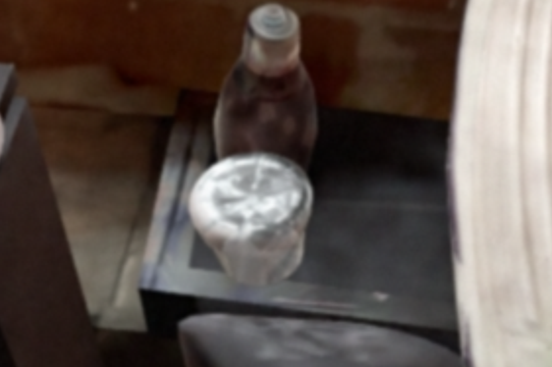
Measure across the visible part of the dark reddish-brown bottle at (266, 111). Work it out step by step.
True size ≈ 9.5 cm
Edges: (218, 105), (316, 118)
Size in the image = √((316 − 218)² + (118 − 105)²) = 99 px
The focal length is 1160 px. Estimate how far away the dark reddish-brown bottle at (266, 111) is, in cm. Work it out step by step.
Distance = focal length × true size / size in the image = 1160 × 9.5 / 99 = 111.3 cm
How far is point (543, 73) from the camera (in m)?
0.896
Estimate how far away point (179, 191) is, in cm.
119.2
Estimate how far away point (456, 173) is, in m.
0.816
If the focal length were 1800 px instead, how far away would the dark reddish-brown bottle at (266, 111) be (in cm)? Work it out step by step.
Distance = focal length × true size / size in the image = 1800 × 9.5 / 99 = 172.7 cm
